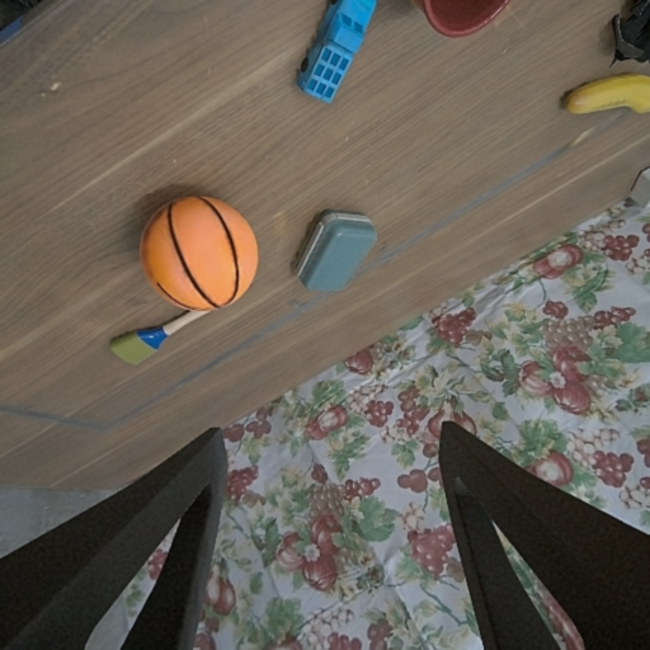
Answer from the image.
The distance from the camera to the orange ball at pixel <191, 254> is 366 mm.
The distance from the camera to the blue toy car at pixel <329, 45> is 344 mm.
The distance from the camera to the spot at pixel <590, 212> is 830 mm.
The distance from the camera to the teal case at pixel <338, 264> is 544 mm.
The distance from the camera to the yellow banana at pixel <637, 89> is 534 mm.
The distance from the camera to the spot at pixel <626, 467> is 686 mm.
